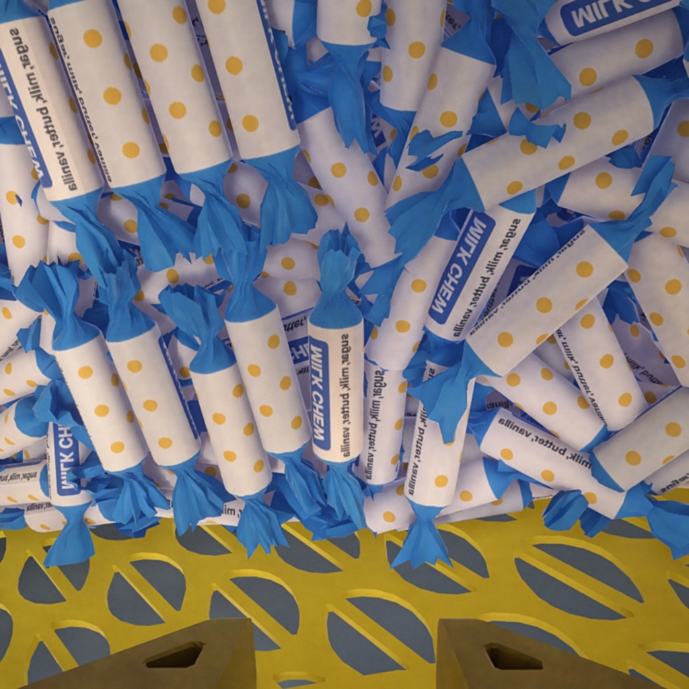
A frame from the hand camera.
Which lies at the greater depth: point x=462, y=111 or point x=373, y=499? The more distant is point x=373, y=499.
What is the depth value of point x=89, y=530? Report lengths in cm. Maybe 21.0 cm.
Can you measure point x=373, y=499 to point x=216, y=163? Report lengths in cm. Looks like 9.5 cm.
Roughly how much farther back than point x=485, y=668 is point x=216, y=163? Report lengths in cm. Around 7.0 cm deeper.
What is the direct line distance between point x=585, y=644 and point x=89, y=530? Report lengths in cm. Just about 13.5 cm.
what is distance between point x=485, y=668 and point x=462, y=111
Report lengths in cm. Looks like 10.4 cm.
